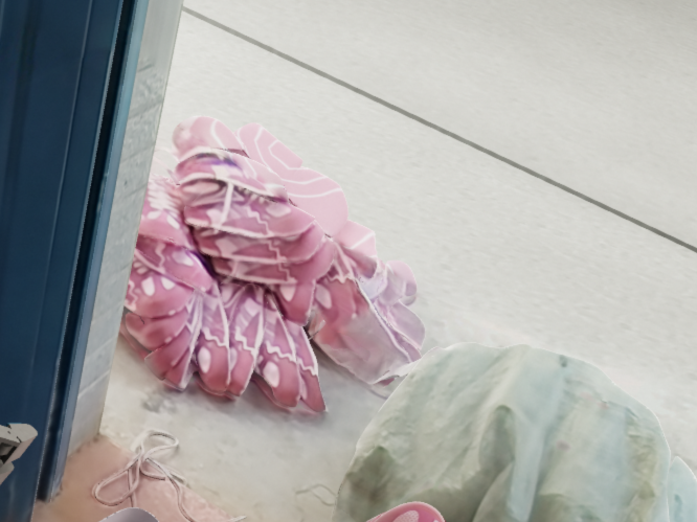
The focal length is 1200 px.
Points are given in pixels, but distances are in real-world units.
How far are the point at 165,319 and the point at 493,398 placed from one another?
60.5 cm

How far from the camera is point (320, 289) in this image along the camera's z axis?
2140 millimetres

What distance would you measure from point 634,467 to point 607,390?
13.8cm

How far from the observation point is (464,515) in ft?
5.40

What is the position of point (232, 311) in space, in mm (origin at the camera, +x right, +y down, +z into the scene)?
(-205, 89, 2126)

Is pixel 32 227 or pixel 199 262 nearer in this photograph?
pixel 32 227

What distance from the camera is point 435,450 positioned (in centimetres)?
169.2

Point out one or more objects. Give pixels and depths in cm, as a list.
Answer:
- pale pink lace [140, 458]: 183.2 cm

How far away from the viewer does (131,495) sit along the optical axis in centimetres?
177.8

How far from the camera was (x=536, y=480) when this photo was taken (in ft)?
5.55

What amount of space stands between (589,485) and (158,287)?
2.631ft

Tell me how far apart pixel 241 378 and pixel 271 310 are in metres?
0.15

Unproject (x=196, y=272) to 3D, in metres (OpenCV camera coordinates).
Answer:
(-0.265, 0.020, 2.089)

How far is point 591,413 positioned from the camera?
177.5 centimetres

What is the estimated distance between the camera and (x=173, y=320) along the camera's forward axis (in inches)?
80.41

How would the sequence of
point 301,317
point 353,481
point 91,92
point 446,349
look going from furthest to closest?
point 301,317 > point 446,349 > point 353,481 > point 91,92

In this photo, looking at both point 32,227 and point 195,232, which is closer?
point 32,227

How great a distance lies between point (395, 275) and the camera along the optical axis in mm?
2294
